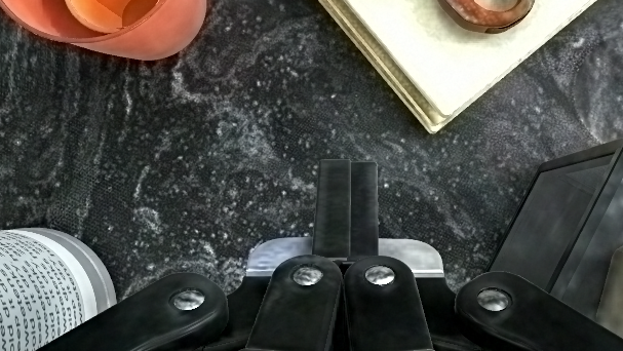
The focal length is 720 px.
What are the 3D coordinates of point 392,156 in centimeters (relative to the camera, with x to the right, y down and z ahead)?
(3.8, -0.9, 33.0)

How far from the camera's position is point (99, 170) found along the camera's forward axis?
1.118 ft

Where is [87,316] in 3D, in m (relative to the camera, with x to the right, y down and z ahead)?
(-0.090, 0.057, 0.303)

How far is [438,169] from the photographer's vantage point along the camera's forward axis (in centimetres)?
32.8

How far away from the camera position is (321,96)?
334 millimetres

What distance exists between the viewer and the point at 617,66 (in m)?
0.323

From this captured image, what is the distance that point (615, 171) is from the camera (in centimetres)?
21.2

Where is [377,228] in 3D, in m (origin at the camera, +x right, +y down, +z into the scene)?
(0.013, 0.010, 0.136)

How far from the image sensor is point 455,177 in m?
0.327

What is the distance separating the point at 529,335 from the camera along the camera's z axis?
0.105 meters

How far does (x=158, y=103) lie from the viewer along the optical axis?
340 mm

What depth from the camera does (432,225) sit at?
12.86 inches
